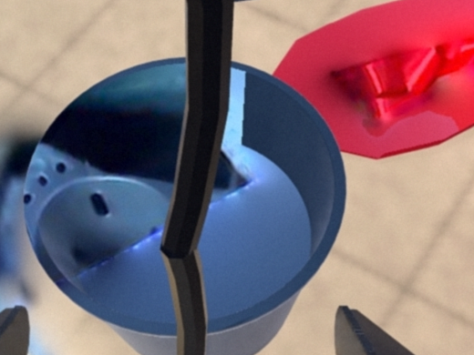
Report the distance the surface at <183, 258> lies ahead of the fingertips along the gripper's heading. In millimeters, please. about 13 millimeters
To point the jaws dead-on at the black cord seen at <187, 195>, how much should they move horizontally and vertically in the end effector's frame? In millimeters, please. 1 millimeter right; 16 millimeters up
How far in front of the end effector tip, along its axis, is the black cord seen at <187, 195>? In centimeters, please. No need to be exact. about 1 centimeter
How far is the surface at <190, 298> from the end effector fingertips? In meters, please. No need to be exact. about 0.02 meters
